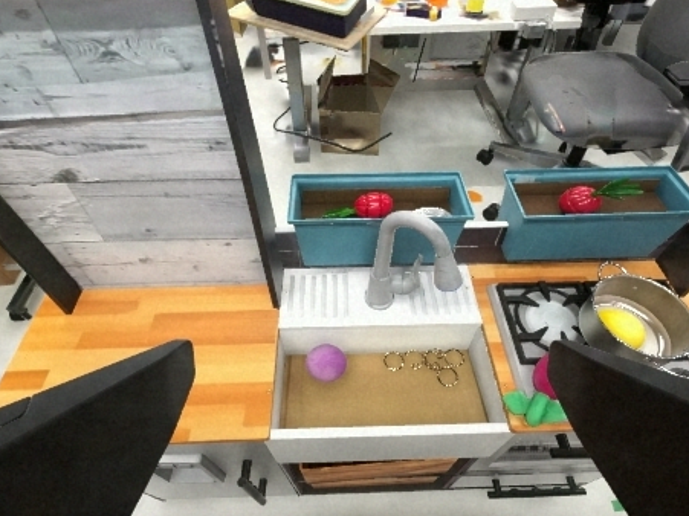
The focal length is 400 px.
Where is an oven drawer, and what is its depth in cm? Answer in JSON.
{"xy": [559, 478], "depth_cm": 87.5}
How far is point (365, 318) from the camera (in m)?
0.642
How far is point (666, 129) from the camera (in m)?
1.130
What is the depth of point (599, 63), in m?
1.333
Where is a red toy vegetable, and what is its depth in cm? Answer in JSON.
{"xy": [371, 202], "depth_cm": 58.9}
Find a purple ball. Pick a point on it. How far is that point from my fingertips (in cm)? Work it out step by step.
Where the fingertips would meet: pixel (371, 361), depth: about 9.8 cm
Purple ball: pixel (323, 357), depth: about 64.5 cm
Forward = object depth - fingertip depth = 64.5 - 9.8 = 54.7 cm
Right of the fingertips: about -4.2 cm
Down from the fingertips: about 14.9 cm
Distance = sqrt(forward^2 + right^2 + down^2) = sqrt(54.7^2 + (-4.2)^2 + 14.9^2) = 56.8 cm
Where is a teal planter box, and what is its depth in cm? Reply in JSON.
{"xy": [547, 229], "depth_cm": 58.6}
